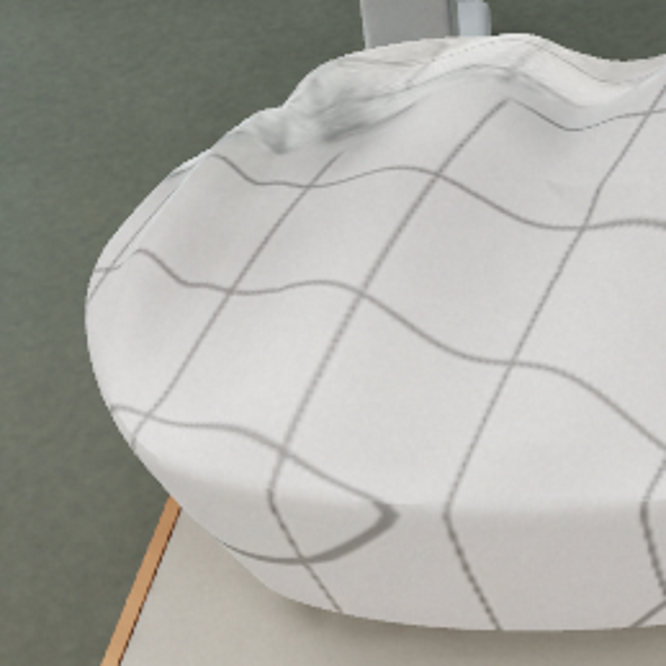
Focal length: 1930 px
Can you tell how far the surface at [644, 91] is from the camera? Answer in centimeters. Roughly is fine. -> 55cm
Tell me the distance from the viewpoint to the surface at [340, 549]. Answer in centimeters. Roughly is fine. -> 51cm
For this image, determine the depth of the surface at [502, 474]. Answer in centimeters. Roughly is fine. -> 49cm
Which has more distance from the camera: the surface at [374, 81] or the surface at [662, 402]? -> the surface at [374, 81]
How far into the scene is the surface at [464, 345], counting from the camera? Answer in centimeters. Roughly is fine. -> 51cm
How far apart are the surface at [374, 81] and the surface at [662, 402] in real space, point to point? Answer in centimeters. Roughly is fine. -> 17cm
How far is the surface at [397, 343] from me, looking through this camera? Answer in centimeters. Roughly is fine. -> 51cm
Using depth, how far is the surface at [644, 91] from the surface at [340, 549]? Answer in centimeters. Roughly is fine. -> 16cm
